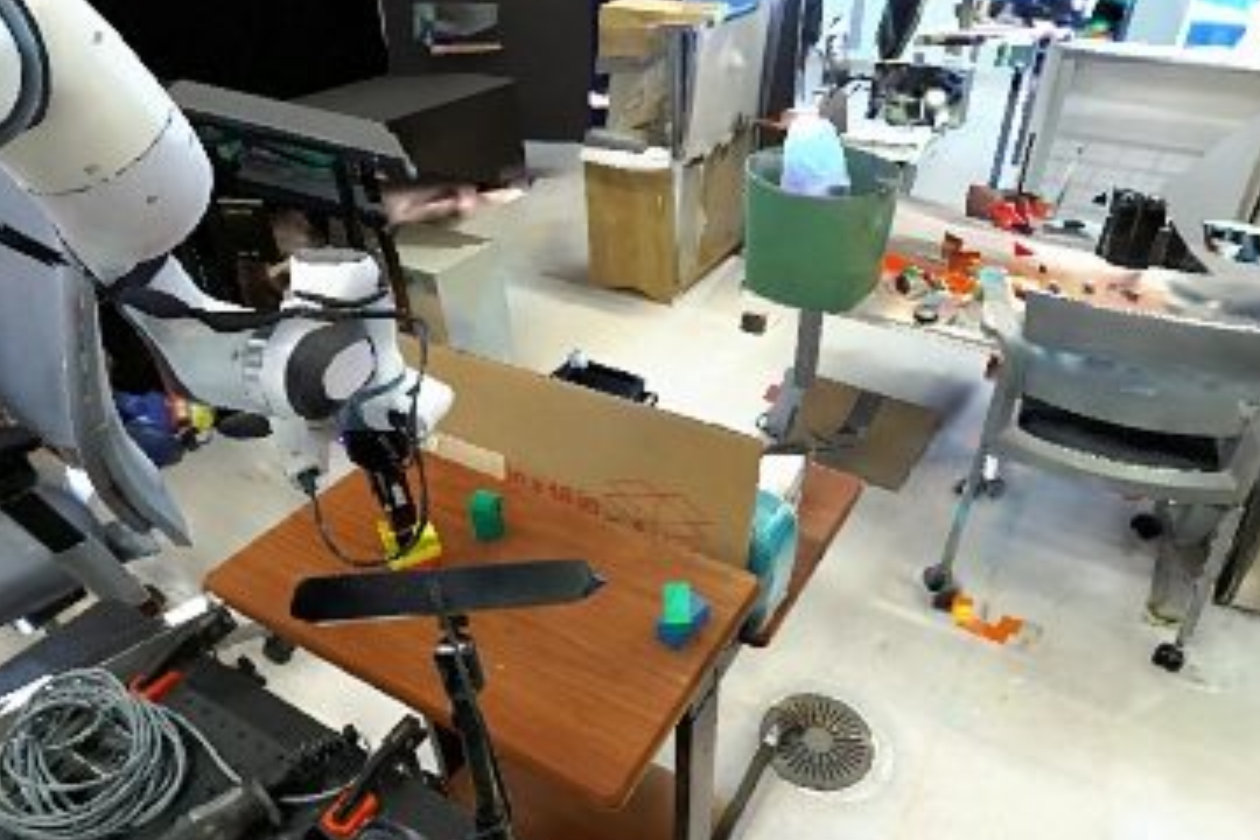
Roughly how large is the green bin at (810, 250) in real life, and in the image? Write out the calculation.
True span ≈ 40.8 cm
Edge pixels: (824, 119), (824, 311)
Apparent span = 311 − 119 = 192 px
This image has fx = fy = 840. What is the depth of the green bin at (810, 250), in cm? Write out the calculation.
Depth = focal length × true span / apparent span = 840 × 40.8 / 192 = 178.5 cm
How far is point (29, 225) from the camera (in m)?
1.321
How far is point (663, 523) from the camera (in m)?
1.078
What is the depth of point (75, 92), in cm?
49.1
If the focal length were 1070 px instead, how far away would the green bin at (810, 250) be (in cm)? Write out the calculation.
Depth = focal length × true span / apparent span = 1070 × 40.8 / 192 = 227.4 cm
